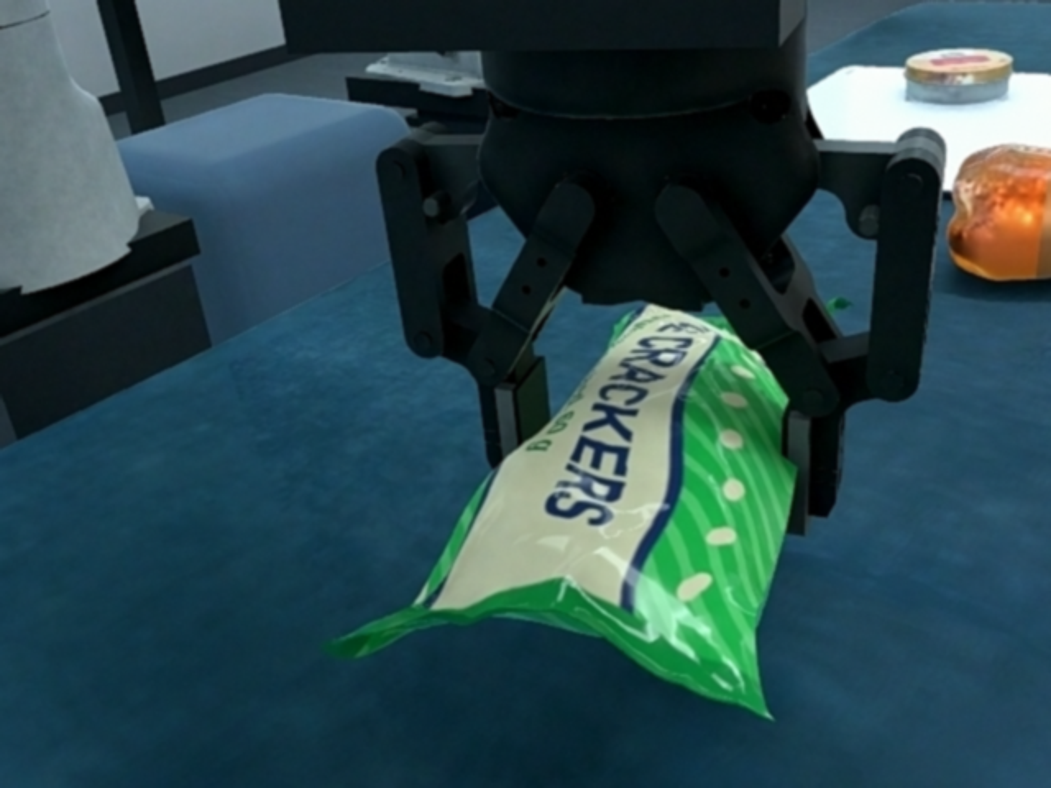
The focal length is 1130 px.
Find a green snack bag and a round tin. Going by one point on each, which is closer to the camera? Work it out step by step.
Green snack bag: pixel (697, 444), depth ≈ 27.6 cm
Round tin: pixel (923, 96), depth ≈ 84.3 cm
Comparison: 27.6 < 84.3
Closer to the camera: green snack bag
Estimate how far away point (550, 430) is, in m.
0.295
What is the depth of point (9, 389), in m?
0.641
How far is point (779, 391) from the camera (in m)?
0.325
